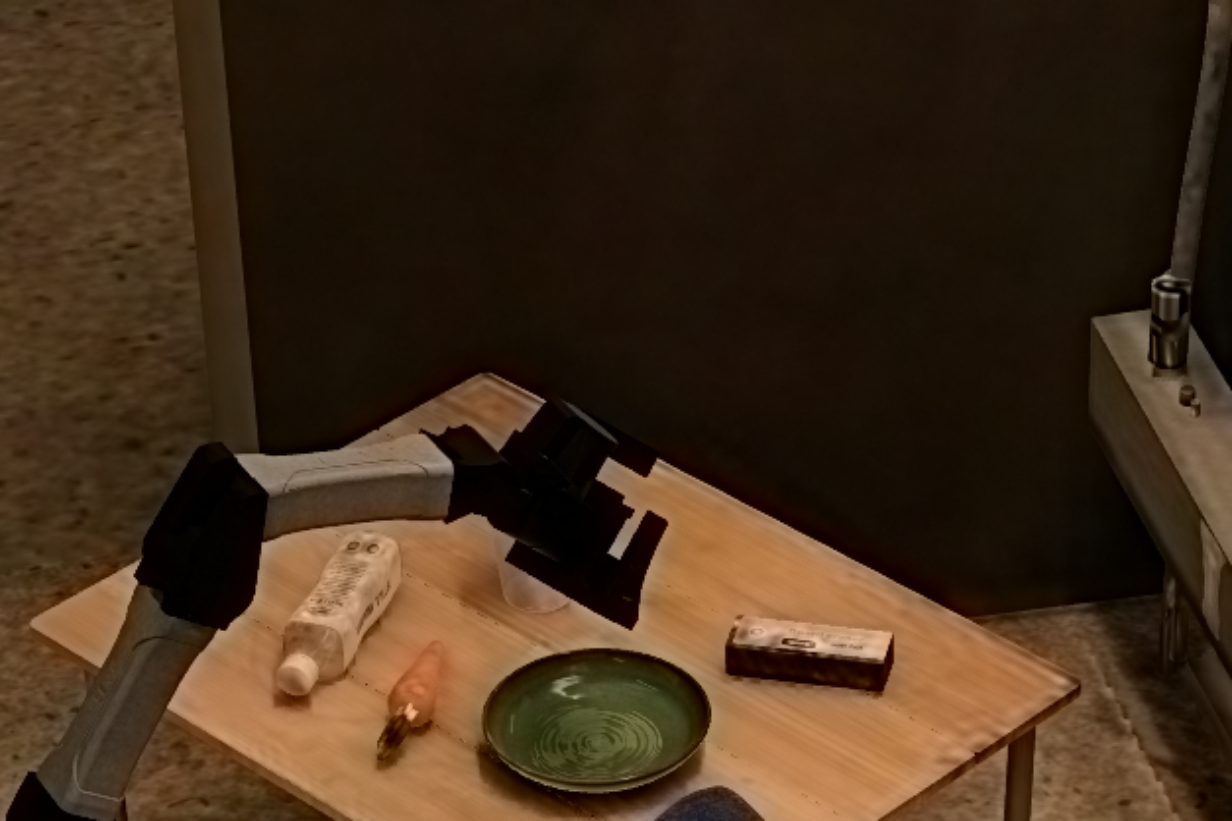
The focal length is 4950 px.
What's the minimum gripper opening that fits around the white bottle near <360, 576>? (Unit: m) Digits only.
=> 0.07
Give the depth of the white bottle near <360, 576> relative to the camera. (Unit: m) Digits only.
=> 4.55
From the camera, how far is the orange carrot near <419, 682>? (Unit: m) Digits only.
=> 4.43
